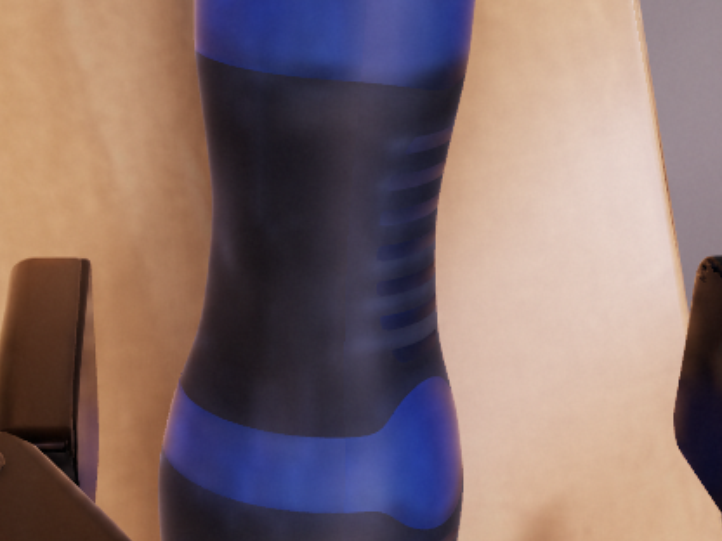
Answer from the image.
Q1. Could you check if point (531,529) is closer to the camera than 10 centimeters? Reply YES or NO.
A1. NO

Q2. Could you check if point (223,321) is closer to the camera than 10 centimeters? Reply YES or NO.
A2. NO

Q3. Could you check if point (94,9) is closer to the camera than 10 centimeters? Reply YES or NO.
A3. NO

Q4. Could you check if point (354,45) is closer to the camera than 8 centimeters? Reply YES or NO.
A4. NO

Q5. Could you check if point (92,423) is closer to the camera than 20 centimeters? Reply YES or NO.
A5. YES

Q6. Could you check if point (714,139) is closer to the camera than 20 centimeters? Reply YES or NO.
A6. NO

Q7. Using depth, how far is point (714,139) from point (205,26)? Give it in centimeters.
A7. about 29.3 centimeters

